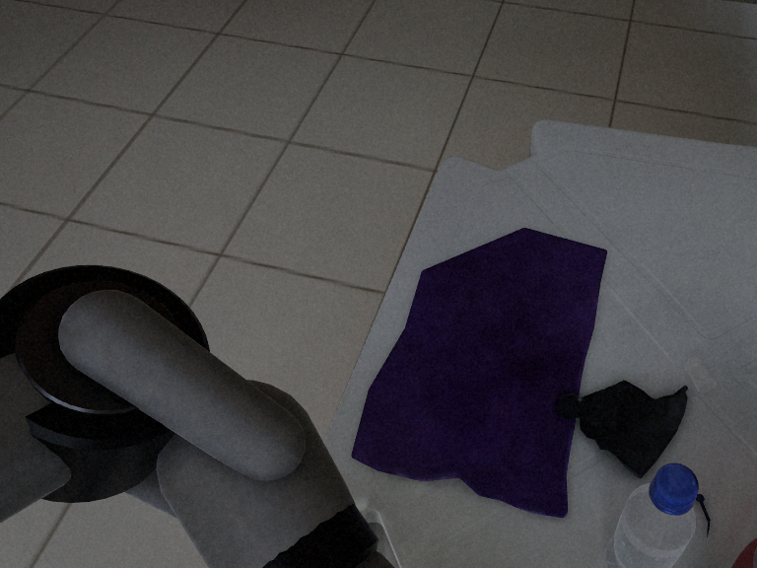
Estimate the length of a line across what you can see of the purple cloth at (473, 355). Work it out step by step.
Physical size ≈ 21.4 cm
Edges: (400, 336), (580, 384)
Size in the image = √((580 - 400)² + (384 - 336)²) = 186 px
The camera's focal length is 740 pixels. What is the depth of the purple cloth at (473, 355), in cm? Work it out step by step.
Depth = focal length × physical size / size in the image = 740 × 21.4 / 186 = 85.1 cm
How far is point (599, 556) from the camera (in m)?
0.702
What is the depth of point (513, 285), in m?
0.908
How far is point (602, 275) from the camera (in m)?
0.920
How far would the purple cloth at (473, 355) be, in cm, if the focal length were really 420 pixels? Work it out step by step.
Depth = focal length × physical size / size in the image = 420 × 21.4 / 186 = 48.3 cm
